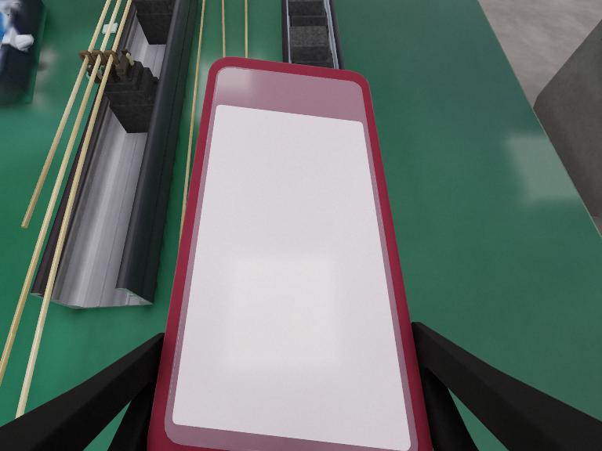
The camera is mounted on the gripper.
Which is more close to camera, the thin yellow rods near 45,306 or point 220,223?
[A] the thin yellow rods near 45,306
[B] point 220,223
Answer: B
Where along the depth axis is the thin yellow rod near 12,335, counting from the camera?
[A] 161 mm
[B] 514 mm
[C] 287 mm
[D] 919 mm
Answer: A
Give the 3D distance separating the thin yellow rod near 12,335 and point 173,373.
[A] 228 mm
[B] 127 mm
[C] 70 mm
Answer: B
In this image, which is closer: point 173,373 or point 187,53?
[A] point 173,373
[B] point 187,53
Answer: A
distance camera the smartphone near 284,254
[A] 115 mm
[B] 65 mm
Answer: A
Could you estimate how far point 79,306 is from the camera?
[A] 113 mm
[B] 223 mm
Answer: B
